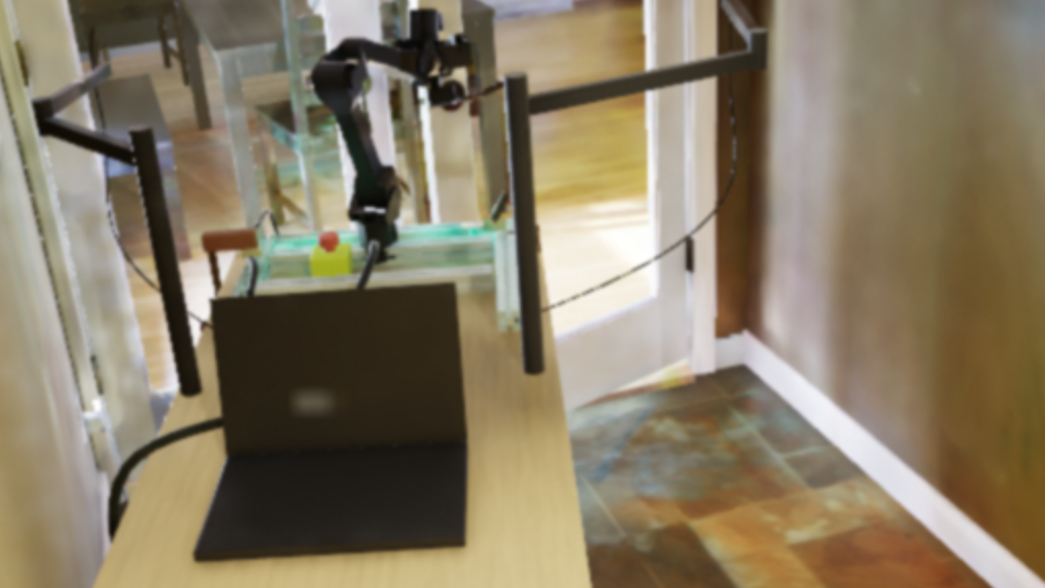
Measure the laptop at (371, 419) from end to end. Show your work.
Real size ≈ 33.8 cm
Opposite edges: (223, 428), (465, 414)
Size in pixels = √((465 − 223)² + (428 − 414)²) = 242 px
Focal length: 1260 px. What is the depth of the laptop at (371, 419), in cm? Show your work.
Distance from the camera = focal length × real size / size in pixels = 1260 × 33.8 / 242 = 176.0 cm
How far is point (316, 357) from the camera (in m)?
1.734
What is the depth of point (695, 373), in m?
3.420
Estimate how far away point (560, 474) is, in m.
1.683
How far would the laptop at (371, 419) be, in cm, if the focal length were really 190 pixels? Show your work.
Distance from the camera = focal length × real size / size in pixels = 190 × 33.8 / 242 = 26.5 cm
